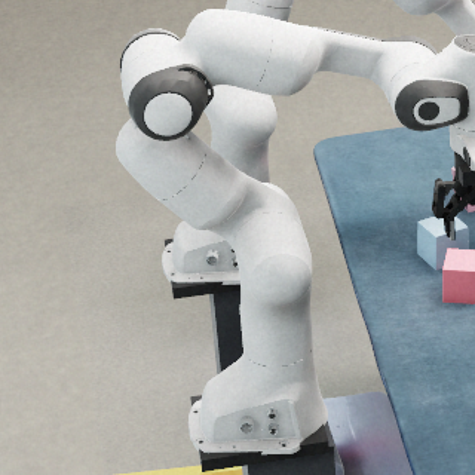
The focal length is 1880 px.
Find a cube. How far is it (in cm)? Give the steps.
Pixel: (466, 273)
Endpoints: (464, 249), (464, 302)
Apparent size = 302 - 249 = 53 px
Physical size ≈ 9.5 cm
Distance = focal length * physical size / apparent size = 1880 * 9.5 / 53 = 337.0 cm
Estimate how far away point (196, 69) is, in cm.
265.1
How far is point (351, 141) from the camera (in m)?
3.879
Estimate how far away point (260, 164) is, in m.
3.342
